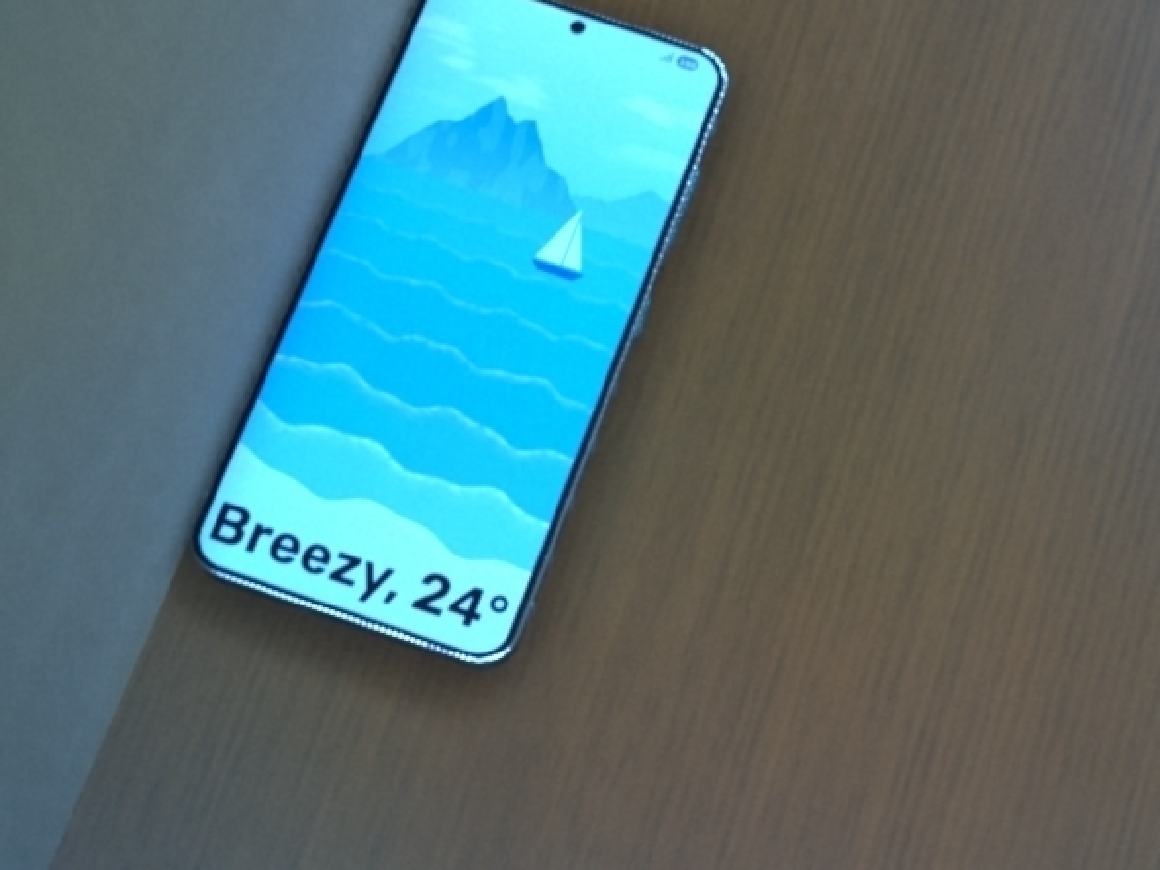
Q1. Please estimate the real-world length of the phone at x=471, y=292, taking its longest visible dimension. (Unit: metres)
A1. 0.147 m

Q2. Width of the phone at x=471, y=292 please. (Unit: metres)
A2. 0.072 m

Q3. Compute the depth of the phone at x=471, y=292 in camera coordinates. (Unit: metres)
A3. 0.546 m

